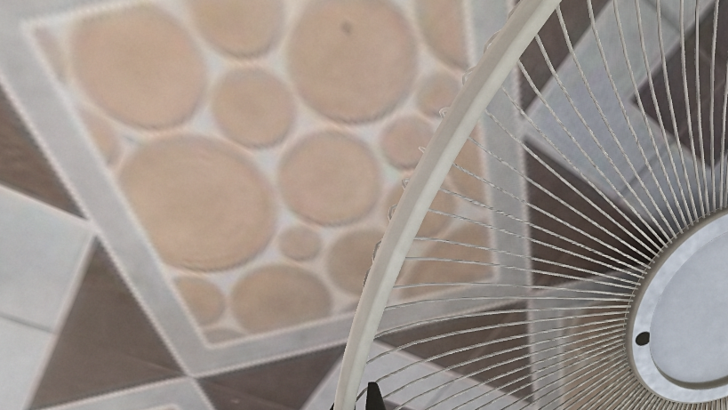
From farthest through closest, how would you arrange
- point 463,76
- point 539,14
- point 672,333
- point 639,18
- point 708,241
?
point 672,333, point 708,241, point 639,18, point 463,76, point 539,14

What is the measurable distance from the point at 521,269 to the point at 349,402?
0.104m

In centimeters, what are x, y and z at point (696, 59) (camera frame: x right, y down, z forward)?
(13.7, -6.0, 13.1)

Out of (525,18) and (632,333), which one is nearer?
(525,18)

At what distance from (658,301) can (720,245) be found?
0.043 m

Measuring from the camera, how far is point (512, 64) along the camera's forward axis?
2.47 inches

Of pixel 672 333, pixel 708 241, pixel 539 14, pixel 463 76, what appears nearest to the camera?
pixel 539 14

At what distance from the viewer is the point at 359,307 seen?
0.084 metres

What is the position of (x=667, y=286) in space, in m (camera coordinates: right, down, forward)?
(0.160, 0.043, 0.175)

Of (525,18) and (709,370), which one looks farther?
(709,370)

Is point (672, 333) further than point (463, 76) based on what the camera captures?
Yes

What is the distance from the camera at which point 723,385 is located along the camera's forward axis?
0.648 feet

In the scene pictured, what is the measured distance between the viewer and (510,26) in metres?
0.066

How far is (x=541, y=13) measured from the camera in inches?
2.37

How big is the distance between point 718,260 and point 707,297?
0.073 feet

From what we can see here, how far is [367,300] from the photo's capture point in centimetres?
7.9

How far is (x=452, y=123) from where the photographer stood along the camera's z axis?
69mm

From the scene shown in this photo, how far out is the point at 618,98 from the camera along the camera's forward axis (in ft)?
0.433

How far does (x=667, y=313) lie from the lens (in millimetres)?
181

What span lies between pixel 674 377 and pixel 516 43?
24.0 cm

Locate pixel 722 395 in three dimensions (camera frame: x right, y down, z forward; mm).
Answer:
(214, 113, 200)

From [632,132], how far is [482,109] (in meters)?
0.120
